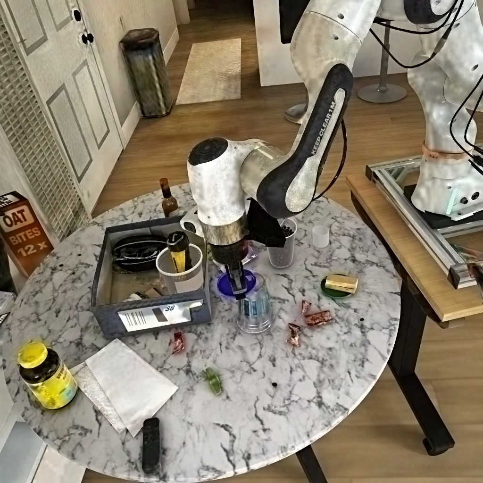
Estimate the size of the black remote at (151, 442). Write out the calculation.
True span ≈ 10.7 cm
Edges: (151, 417), (151, 473)
Apparent span = 473 - 417 = 56 px
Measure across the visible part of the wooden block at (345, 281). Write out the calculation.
True span ≈ 7.8 cm
Edges: (326, 278), (357, 283)
Apparent span = √((357 - 326)² + (283 - 278)²) = 31 px
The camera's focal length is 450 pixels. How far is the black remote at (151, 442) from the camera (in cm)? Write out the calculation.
Depth = focal length · true span / apparent span = 450 · 10.7 / 56 = 86.0 cm
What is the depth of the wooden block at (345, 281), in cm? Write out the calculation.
Depth = focal length · true span / apparent span = 450 · 7.8 / 31 = 113.2 cm
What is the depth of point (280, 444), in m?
0.871
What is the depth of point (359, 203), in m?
1.428
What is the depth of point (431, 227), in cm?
116.4
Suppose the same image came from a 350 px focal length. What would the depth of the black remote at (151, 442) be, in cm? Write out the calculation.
Depth = focal length · true span / apparent span = 350 · 10.7 / 56 = 66.9 cm
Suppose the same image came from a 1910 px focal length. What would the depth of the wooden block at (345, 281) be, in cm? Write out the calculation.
Depth = focal length · true span / apparent span = 1910 · 7.8 / 31 = 480.6 cm
